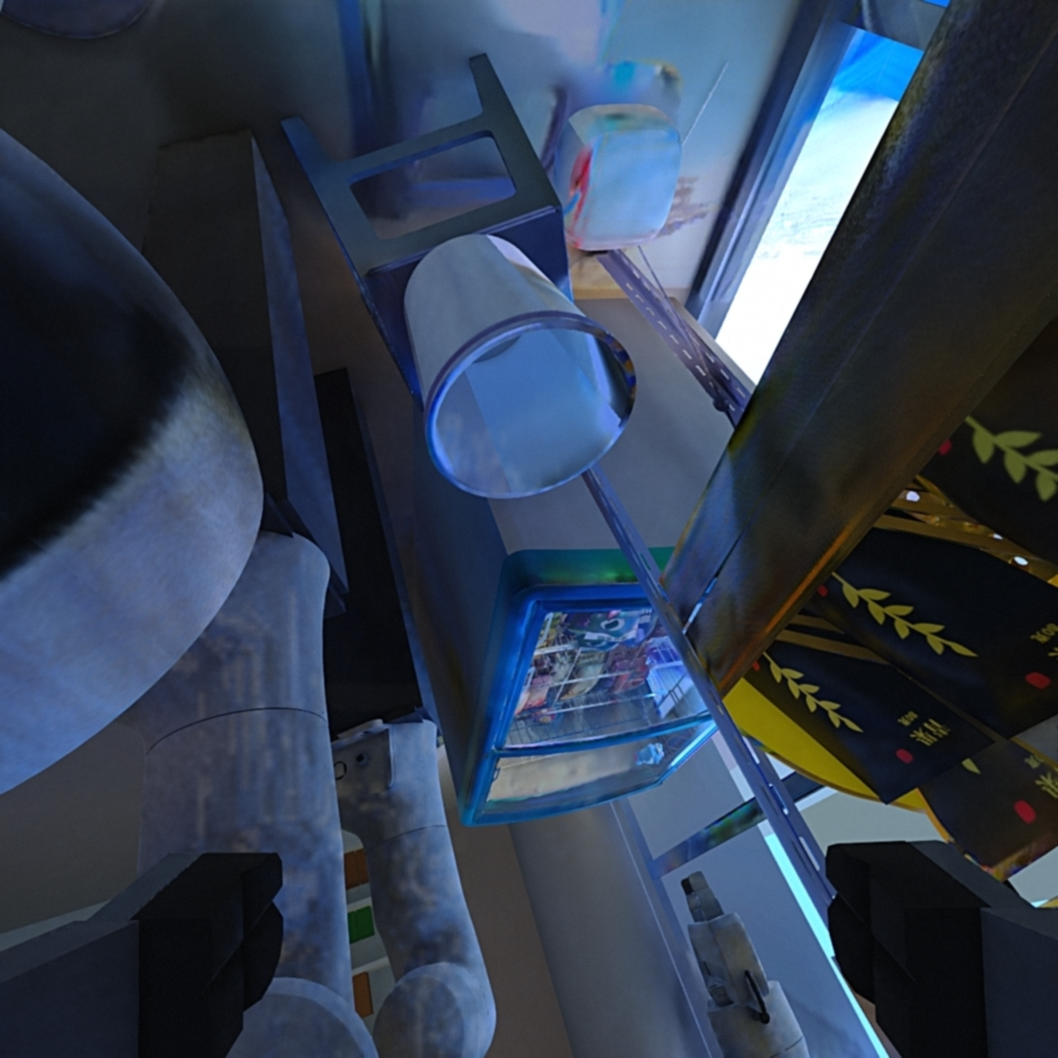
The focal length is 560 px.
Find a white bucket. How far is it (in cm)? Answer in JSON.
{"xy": [499, 351], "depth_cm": 81.3}
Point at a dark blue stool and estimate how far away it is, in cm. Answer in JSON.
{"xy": [368, 259], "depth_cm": 68.8}
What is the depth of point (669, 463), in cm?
94.5
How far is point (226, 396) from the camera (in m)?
0.237
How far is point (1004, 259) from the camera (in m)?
0.259
